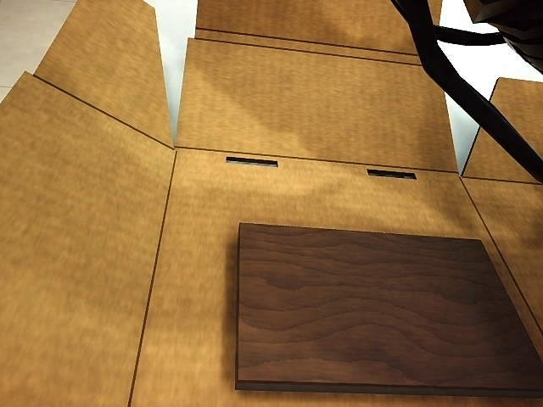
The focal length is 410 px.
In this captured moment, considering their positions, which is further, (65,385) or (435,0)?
(435,0)

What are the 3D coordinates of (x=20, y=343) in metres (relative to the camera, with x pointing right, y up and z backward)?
(-0.066, -0.037, -0.106)

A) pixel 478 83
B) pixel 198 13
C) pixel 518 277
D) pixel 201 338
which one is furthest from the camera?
pixel 478 83

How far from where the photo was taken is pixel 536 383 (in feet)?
0.431

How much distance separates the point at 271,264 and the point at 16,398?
83 mm

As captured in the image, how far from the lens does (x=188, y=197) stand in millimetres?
174

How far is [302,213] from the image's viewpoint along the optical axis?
7.01 inches

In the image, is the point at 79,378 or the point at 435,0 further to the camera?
the point at 435,0

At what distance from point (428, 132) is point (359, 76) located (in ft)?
0.158

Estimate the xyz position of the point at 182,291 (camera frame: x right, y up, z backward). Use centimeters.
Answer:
(-3.1, -3.1, -14.3)

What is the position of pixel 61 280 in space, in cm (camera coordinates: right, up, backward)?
(-6.4, -2.3, -12.2)

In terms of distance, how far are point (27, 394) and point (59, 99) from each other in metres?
0.113

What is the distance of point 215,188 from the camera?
0.591 feet

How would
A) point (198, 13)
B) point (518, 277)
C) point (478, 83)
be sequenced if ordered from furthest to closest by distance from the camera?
point (478, 83) → point (198, 13) → point (518, 277)

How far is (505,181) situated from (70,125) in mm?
209

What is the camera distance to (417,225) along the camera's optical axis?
0.604 ft

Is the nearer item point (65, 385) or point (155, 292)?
point (65, 385)

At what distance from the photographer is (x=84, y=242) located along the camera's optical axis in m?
0.135

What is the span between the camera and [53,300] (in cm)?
11.8

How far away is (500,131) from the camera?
128 mm

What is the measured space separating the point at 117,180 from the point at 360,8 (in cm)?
16.5

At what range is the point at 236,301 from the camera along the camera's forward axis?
143mm

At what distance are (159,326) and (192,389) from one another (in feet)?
0.075
